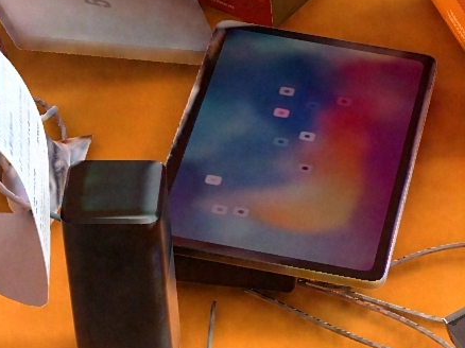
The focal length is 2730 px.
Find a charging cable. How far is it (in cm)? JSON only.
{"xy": [304, 314], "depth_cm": 157.8}
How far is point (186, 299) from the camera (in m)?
1.606
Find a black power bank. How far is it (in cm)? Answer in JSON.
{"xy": [121, 314], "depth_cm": 150.9}
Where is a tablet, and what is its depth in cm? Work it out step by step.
Pixel: (298, 132)
Edge pixels: (172, 145), (408, 186)
Apparent span = sqrt((408 - 172)**2 + (186 - 145)**2) = 240 px
True span ~ 14.3 cm
Distance = focal length * true span / apparent span = 2730 * 14.3 / 240 = 162.7 cm
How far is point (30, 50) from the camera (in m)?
1.800
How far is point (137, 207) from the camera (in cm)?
147.0
